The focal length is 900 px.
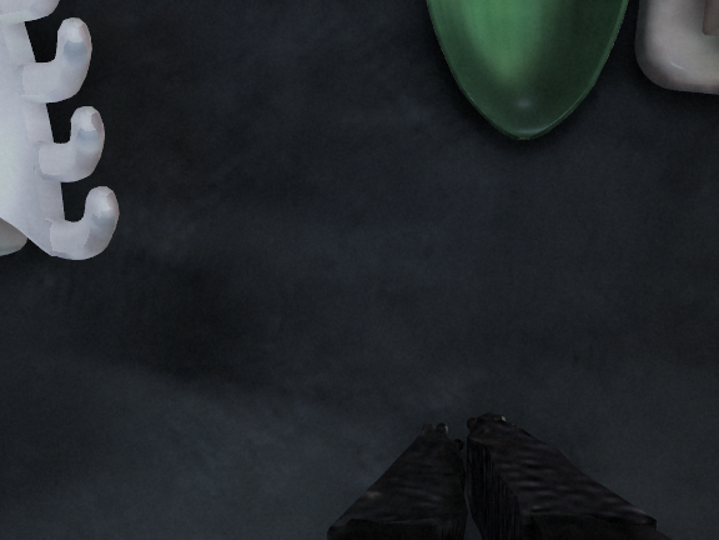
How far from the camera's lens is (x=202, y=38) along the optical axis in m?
0.15

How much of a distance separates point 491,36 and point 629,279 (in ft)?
0.15

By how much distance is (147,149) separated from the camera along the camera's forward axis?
0.16 metres

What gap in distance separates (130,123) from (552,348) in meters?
0.08

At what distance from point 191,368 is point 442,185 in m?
0.05

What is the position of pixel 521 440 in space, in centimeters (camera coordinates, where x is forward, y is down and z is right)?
(11.2, 2.1, 2.0)

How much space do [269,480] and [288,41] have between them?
0.08m

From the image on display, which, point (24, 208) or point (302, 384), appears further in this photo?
point (302, 384)

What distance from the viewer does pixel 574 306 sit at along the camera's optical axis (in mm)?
153

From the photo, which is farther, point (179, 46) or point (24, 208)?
point (179, 46)

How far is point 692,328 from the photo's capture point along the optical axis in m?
0.15

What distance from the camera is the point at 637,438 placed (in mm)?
154

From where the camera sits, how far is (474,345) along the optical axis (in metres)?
0.15

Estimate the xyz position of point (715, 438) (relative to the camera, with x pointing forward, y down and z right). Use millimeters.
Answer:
(154, 29, 61)

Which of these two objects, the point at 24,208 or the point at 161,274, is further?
the point at 161,274

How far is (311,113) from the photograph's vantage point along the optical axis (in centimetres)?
15.3

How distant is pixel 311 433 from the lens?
6.22 inches
